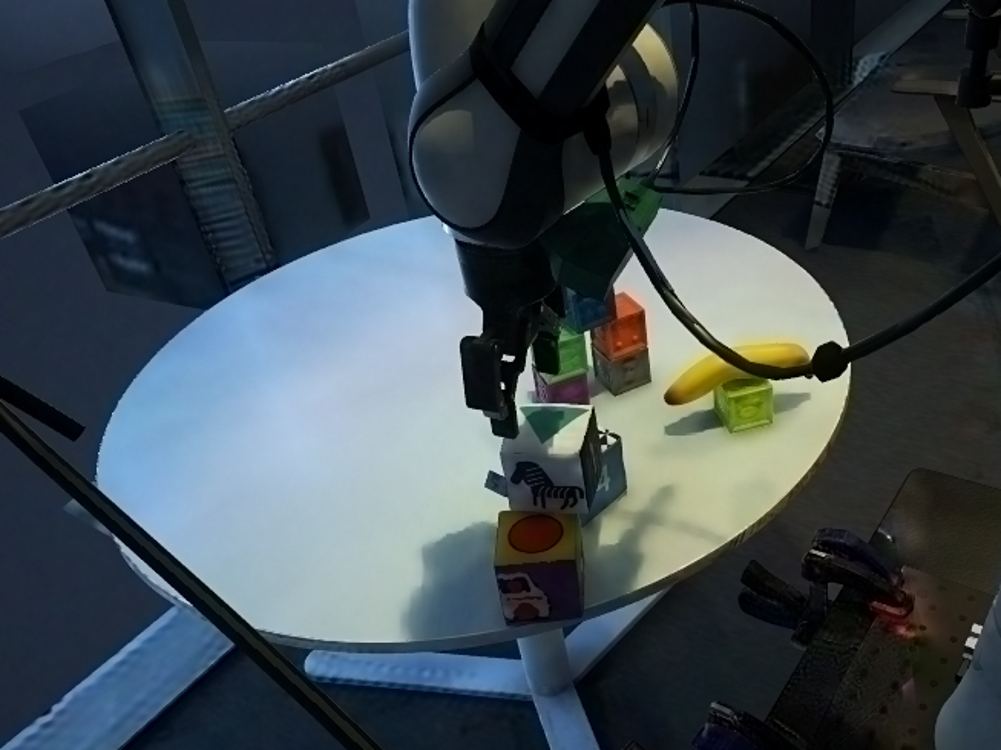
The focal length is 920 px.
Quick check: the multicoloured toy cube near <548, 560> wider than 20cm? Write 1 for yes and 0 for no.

0

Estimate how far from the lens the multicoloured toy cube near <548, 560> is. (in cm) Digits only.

83.3

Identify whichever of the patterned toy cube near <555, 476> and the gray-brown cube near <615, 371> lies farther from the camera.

gray-brown cube

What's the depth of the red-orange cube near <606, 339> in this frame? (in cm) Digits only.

111.9

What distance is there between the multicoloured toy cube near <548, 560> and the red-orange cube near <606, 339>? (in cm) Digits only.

37.3

